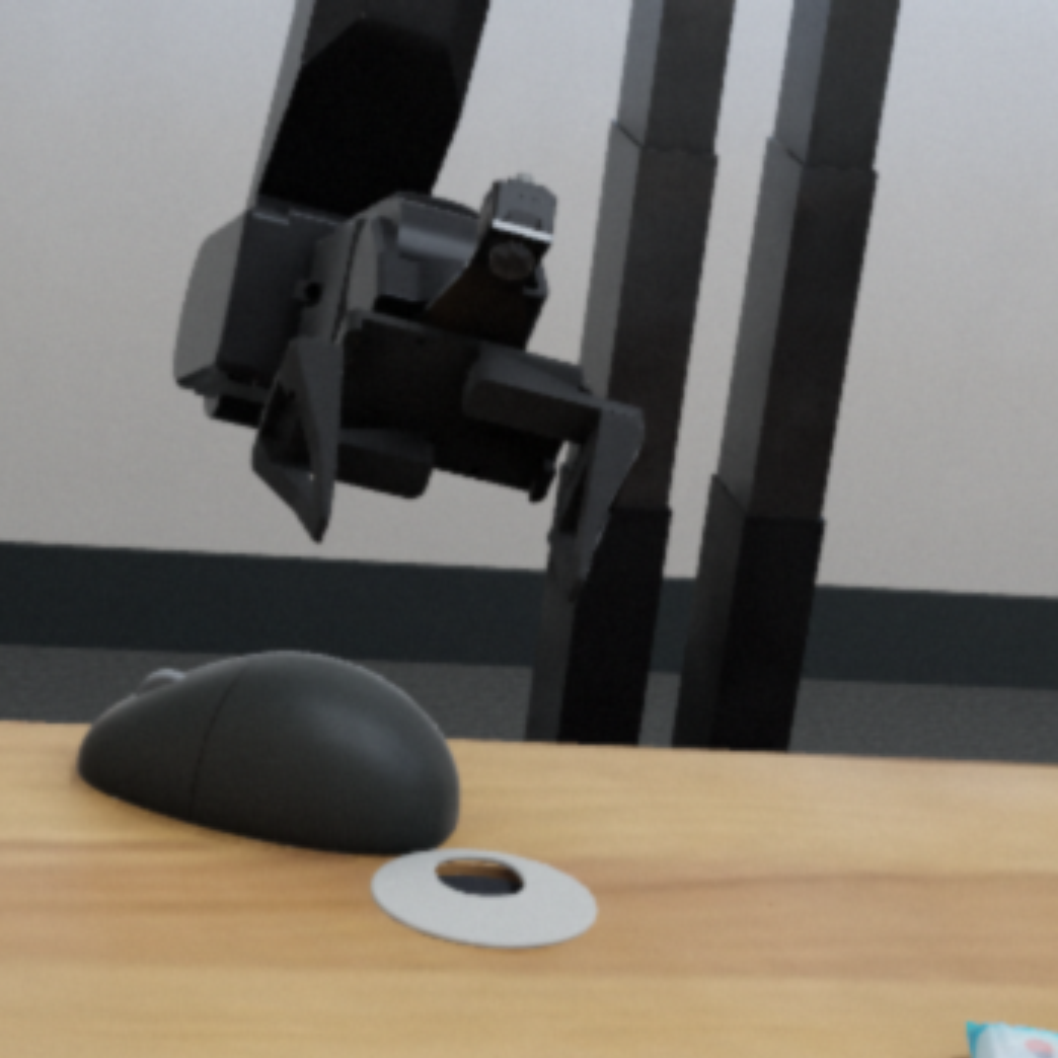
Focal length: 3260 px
Query: real length of the black computer mouse at column 211, row 737 (inches)?
Result: 4.4
Query: So how far away from us is the black computer mouse at column 211, row 737 in this picture (inches)?
Result: 39.4
